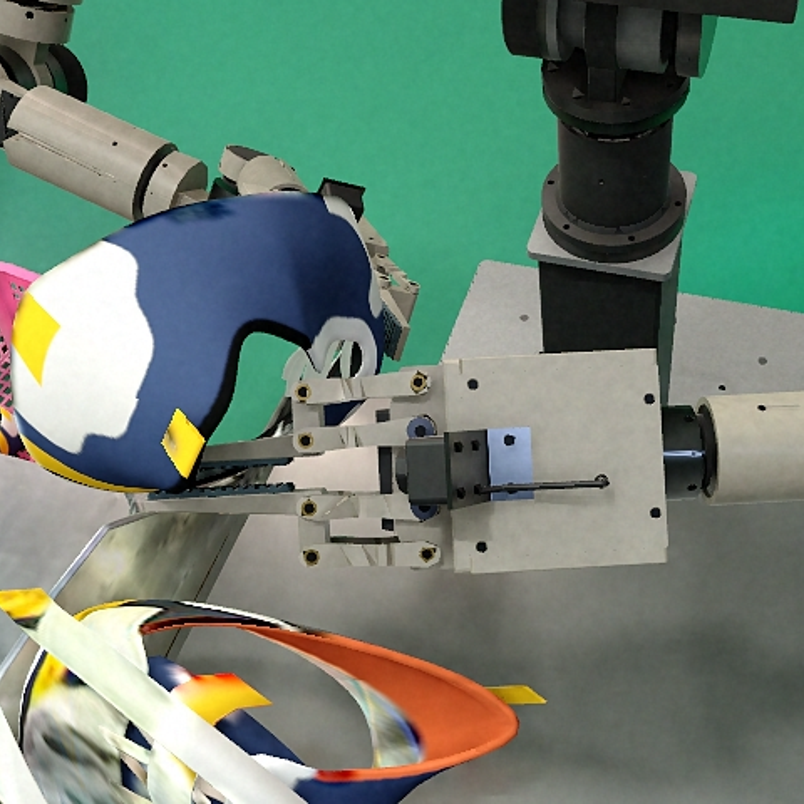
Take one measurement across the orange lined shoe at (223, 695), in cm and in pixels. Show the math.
Actual size ≈ 28.9 cm
Endpoints: (21, 695), (539, 695)
Size in pixels = 539 − 21 = 518 px
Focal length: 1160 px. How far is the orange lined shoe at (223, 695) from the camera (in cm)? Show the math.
Depth = focal length × actual size ÷ size in pixels = 1160 × 28.9 ÷ 518 = 64.7 cm
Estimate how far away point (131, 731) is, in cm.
63.3
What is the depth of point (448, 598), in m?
0.80
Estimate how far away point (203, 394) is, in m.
0.39
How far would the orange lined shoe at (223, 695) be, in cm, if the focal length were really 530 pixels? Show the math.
Depth = focal length × actual size ÷ size in pixels = 530 × 28.9 ÷ 518 = 29.6 cm
